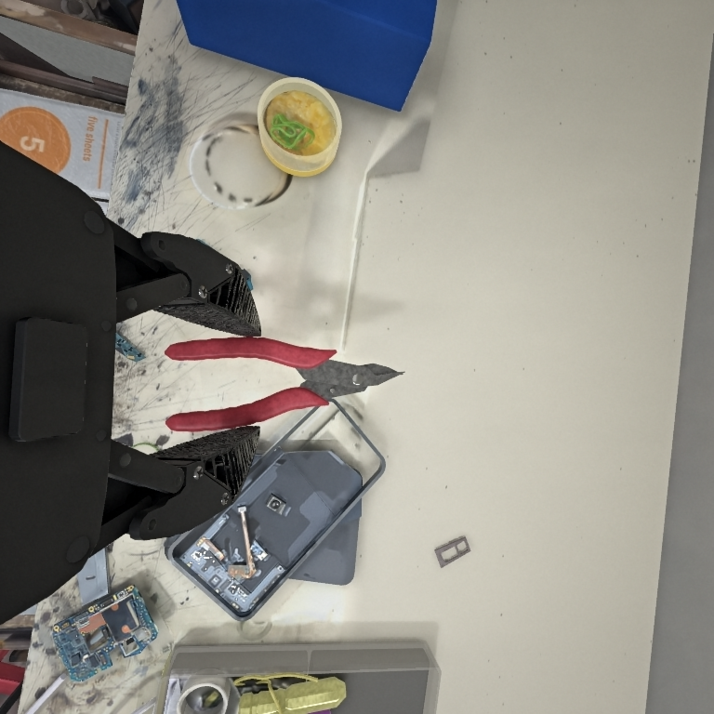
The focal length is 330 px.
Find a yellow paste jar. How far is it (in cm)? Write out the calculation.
Pixel: (321, 115)
Edges: (258, 124), (341, 124)
Size in the image = 341 - 258 = 83 px
Physical size ~ 6.6 cm
Depth = focal length * physical size / size in the image = 330 * 6.6 / 83 = 26.2 cm
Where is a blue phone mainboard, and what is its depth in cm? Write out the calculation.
Pixel: (80, 643)
Edges: (59, 657), (148, 612)
Size in the image = sqrt((148 - 59)**2 + (657 - 612)**2) = 100 px
Physical size ~ 7.4 cm
Depth = focal length * physical size / size in the image = 330 * 7.4 / 100 = 24.4 cm
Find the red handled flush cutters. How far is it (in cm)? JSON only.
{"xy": [313, 362], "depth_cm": 20.1}
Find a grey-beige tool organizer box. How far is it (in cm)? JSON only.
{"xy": [199, 664], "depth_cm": 24.8}
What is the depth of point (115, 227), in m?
0.10
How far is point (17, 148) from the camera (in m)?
0.31
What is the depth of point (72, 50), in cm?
33.7
